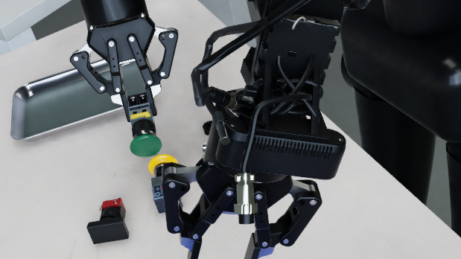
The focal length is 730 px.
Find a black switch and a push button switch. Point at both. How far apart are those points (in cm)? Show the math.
Black switch: at (116, 224), depth ≈ 88.9 cm
Push button switch: at (139, 110), depth ≈ 89.9 cm
Difference in the image plane ≈ 14.2 cm
Depth difference = 89.9 - 88.9 = 1.0 cm
Straight-line distance = sqrt(difference in the image plane^2 + depth difference^2) = sqrt(14.2^2 + 1.0^2) = 14.2 cm
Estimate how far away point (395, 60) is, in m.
0.953
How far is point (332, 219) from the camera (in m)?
0.834
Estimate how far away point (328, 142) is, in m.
0.511
